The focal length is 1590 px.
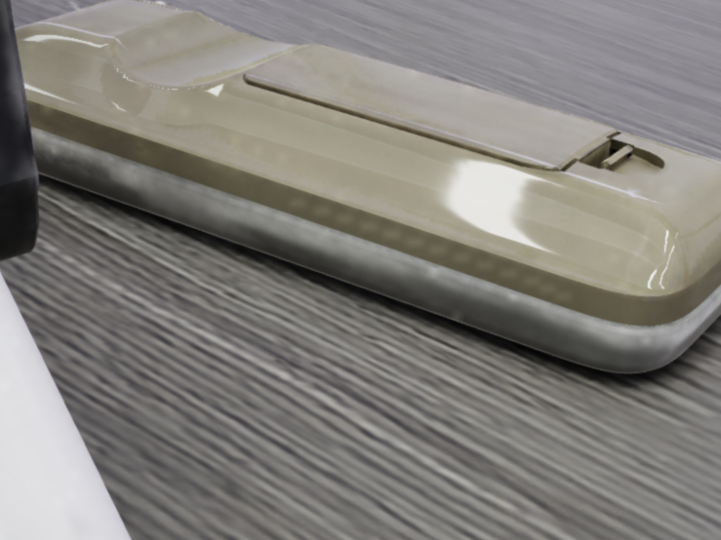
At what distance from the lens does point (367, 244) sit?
22.8 centimetres

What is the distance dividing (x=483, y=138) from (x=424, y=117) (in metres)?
0.011

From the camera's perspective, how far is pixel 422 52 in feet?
1.122

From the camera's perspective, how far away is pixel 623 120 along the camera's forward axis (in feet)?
1.032

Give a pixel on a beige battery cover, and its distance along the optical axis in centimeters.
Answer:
[491,128], 23.5 centimeters

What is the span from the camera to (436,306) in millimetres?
226

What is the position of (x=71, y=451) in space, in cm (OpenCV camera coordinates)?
(-1.7, 1.1, 9.5)

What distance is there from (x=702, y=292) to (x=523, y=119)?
0.040 meters

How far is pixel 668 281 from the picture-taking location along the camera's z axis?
21.2 centimetres

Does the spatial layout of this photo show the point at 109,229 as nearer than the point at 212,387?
No

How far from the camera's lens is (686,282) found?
214 millimetres

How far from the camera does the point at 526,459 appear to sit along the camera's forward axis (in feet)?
0.652

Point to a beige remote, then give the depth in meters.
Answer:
[360, 193], 0.232 meters

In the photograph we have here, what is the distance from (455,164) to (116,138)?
55mm

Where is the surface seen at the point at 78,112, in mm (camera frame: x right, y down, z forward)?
(-45, -25, 253)

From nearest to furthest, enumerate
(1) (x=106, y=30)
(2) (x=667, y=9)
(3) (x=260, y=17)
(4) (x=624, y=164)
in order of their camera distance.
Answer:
(4) (x=624, y=164), (1) (x=106, y=30), (3) (x=260, y=17), (2) (x=667, y=9)

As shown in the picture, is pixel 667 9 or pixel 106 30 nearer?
pixel 106 30

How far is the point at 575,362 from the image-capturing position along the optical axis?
21.9cm

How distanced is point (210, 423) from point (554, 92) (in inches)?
5.90
